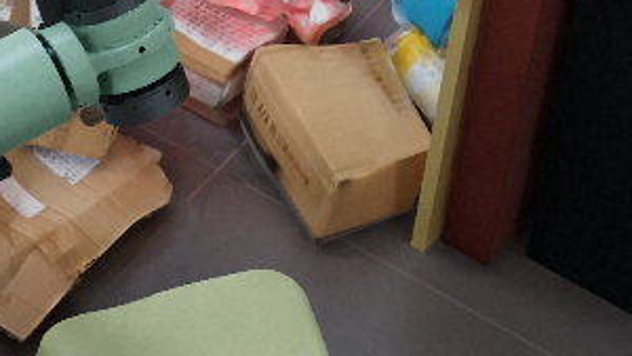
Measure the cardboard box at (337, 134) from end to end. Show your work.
Actual size ≈ 22.4 cm
Endpoints: (289, 44), (383, 220)
Size in the image = √((383 − 289)² + (220 − 44)²) = 200 px
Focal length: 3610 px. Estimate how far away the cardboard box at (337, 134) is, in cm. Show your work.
Distance = focal length × actual size / size in the image = 3610 × 22.4 / 200 = 404.3 cm
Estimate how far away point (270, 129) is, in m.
4.033
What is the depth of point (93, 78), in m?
3.201
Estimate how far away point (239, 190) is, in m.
4.051
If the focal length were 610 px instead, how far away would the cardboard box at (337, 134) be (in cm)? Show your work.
Distance = focal length × actual size / size in the image = 610 × 22.4 / 200 = 68.3 cm
